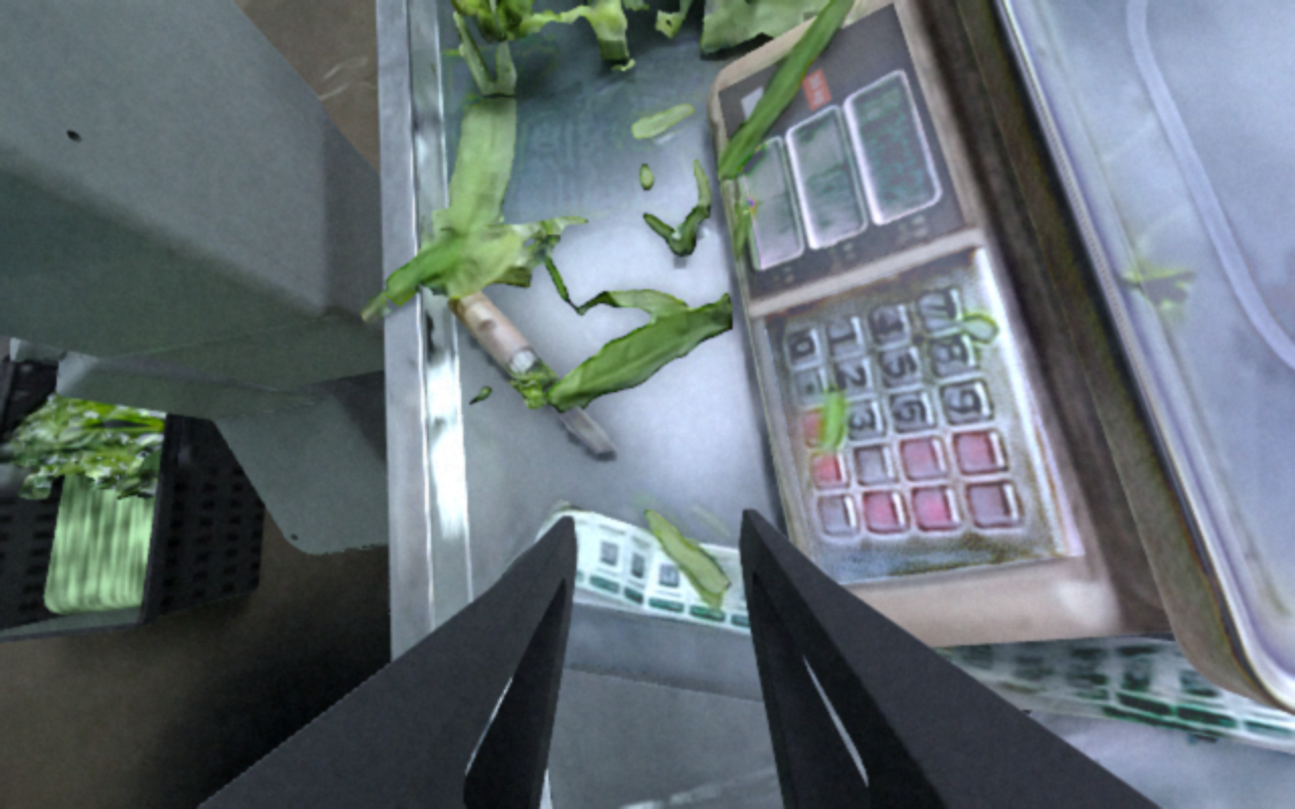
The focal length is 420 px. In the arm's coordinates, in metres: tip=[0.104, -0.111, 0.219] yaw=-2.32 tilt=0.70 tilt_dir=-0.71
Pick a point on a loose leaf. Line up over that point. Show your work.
Loose leaf: at (488, 247)
Going straight down, the gripper lands at: (664, 509)
Offset right in the picture ≈ -0.097 m
Offset up in the picture ≈ 0.145 m
Picture right, in the arm's axes = (cos(yaw), sin(yaw)) = (cos(-2.32), sin(-2.32)) = (-0.681, -0.732)
Picture up, in the arm's axes = (-sin(yaw), cos(yaw)) = (0.732, -0.681)
Move = offset right × picture right + offset up × picture up = -0.097 × (-0.681, -0.732) + 0.145 × (0.732, -0.681) = (0.172, -0.028) m
New position = tip + move = (0.104, -0.111) + (0.172, -0.028) = (0.276, -0.139) m
Length of the move = √(0.172² + (-0.028)²) = 0.174 m
Already lined up (within 0.02 m)? 0.174 ≥ 0.02, so no
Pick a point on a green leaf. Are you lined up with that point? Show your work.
Green leaf: at (778, 85)
Going straight down, the gripper lands at: (664, 509)
Offset right in the picture ≈ 0.066 m
Offset up in the picture ≈ 0.231 m
Picture right, in the arm's axes = (cos(yaw), sin(yaw)) = (cos(-2.32), sin(-2.32)) = (-0.681, -0.732)
Picture up, in the arm's axes = (-sin(yaw), cos(yaw)) = (0.732, -0.681)
Move = offset right × picture right + offset up × picture up = 0.066 × (-0.681, -0.732) + 0.231 × (0.732, -0.681) = (0.124, -0.206) m
New position = tip + move = (0.104, -0.111) + (0.124, -0.206) = (0.228, -0.317) m
Length of the move = √(0.124² + (-0.206)²) = 0.240 m
Lined up (within 0.02 m)? 0.240 ≥ 0.02, so no
